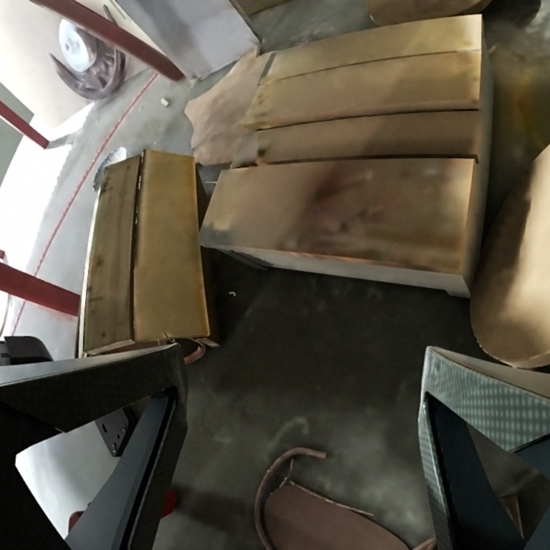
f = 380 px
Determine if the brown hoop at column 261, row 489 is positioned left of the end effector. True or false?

true

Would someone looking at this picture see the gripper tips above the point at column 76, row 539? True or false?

true

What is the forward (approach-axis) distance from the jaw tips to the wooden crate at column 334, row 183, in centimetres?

about 18.4 centimetres

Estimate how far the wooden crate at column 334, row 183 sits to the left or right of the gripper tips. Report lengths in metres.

0.011 metres right

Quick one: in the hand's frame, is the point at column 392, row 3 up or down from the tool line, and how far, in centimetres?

25.1 centimetres up

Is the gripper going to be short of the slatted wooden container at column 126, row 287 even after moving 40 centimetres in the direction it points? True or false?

false

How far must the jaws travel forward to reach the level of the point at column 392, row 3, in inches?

about 14.3 inches

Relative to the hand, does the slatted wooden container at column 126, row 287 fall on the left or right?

left

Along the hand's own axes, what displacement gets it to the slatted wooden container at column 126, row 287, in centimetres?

16.5 centimetres left, 4.6 centimetres down, 19.2 centimetres forward

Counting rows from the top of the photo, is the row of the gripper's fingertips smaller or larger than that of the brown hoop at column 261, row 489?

smaller

